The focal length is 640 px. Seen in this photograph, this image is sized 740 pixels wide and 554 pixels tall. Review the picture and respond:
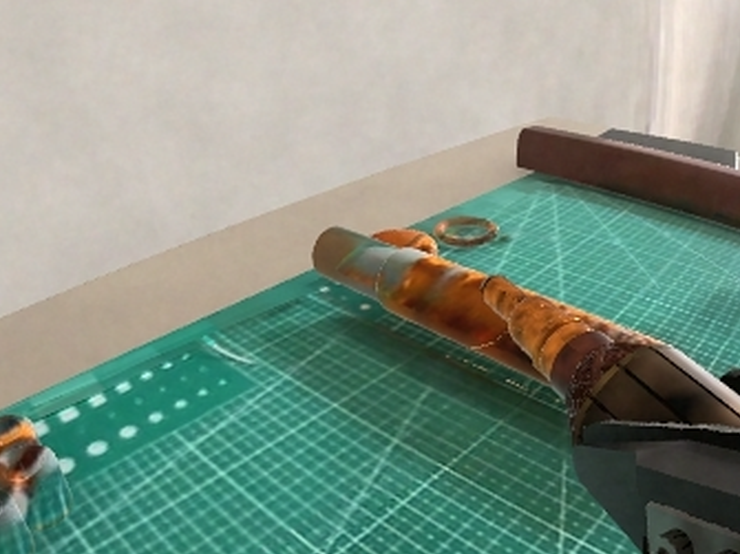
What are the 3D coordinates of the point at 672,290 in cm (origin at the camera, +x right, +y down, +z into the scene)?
(14.9, 0.6, 29.2)

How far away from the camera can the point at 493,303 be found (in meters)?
0.174

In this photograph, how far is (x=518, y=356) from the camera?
22.5cm

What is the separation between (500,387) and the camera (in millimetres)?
232

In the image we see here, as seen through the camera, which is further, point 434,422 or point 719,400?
point 434,422

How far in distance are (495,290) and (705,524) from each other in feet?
0.359

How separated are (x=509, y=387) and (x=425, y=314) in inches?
1.81

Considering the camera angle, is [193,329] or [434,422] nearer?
[434,422]

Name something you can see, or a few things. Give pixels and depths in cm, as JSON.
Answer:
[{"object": "long reddish-brown bar", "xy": [710, 182], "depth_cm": 36.6}]

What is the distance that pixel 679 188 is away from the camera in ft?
1.253

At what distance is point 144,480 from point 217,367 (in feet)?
0.223

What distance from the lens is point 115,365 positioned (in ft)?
0.845

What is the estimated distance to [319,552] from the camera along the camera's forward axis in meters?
0.166

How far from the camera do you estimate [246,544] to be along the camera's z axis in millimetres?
170

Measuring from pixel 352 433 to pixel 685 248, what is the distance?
233mm

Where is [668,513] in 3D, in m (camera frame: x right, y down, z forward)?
(0.040, 0.031, 0.075)

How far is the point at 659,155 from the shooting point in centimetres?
39.9
